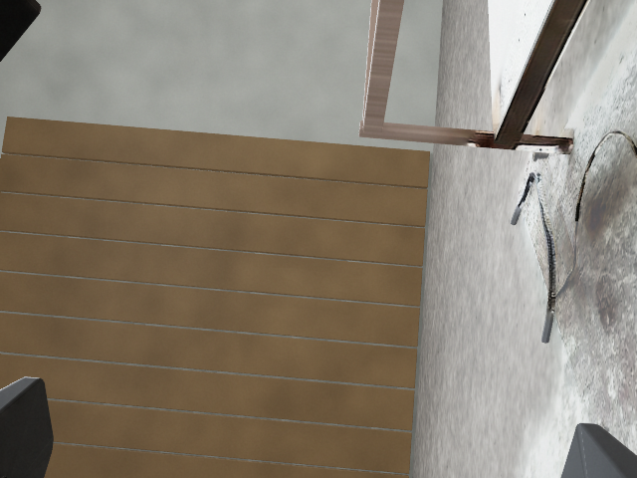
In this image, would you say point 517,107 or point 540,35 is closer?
point 540,35

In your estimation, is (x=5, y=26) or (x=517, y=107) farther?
(x=517, y=107)

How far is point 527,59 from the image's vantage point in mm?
1342

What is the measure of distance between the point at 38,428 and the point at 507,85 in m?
1.464

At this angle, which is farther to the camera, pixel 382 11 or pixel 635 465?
pixel 382 11

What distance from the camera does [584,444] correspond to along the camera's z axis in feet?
0.354

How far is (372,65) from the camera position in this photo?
137.5 cm

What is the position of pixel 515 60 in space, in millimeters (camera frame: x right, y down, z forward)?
(371, -337, 1431)

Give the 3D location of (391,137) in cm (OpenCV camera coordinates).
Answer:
(15.2, -20.9, 157.2)

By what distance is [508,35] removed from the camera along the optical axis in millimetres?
1507

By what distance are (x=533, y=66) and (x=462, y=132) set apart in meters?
0.258

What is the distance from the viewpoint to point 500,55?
1.565 metres

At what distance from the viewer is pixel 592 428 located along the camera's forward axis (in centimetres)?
10.8

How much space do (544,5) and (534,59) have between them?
97 millimetres

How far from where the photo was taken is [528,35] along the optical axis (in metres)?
1.349

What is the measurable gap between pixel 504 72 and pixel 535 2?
0.217 metres

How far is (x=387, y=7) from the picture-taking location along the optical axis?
1.243m
